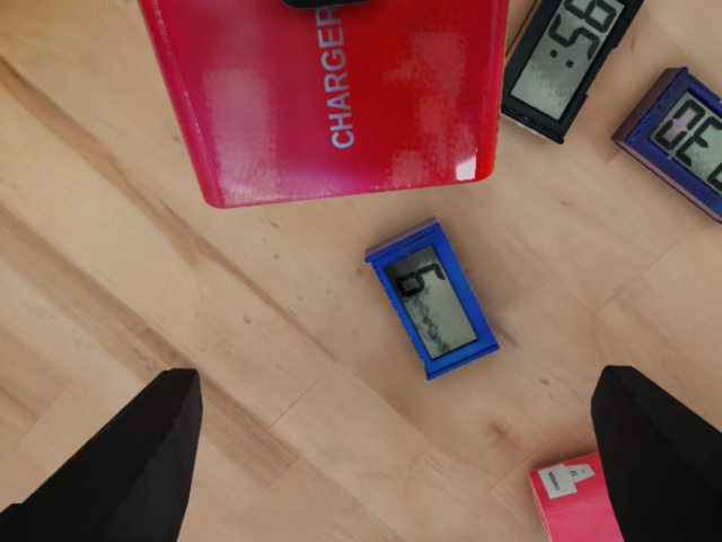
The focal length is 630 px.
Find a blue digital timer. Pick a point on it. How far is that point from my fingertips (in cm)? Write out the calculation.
Where the fingertips would meet: at (395, 375), depth ≈ 9.6 cm
Blue digital timer: at (421, 287), depth ≈ 25.7 cm
Forward = object depth - fingertip depth = 25.7 - 9.6 = 16.1 cm
Right of the fingertips ≈ 2.0 cm
Down from the fingertips ≈ -0.9 cm
Distance = √(forward² + right² + down²) = √(16.1² + 2.0² + (-0.9)²) = 16.2 cm
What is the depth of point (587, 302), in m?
0.27
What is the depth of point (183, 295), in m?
0.27
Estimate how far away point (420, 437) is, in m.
0.29
